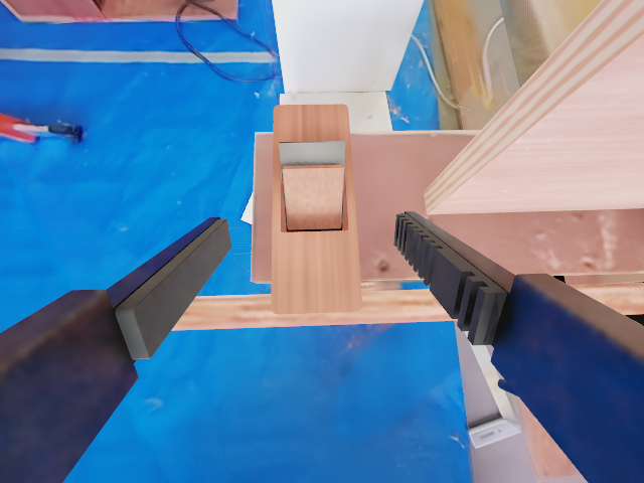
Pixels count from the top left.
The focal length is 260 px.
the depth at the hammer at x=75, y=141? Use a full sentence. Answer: The depth of the hammer at x=75, y=141 is 31.6 inches.
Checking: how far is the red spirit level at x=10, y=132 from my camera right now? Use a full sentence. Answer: The distance from the camera to the red spirit level at x=10, y=132 is 28.2 inches.
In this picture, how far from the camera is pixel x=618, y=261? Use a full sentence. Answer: The camera sees pixel x=618, y=261 at a depth of 6.0 inches.
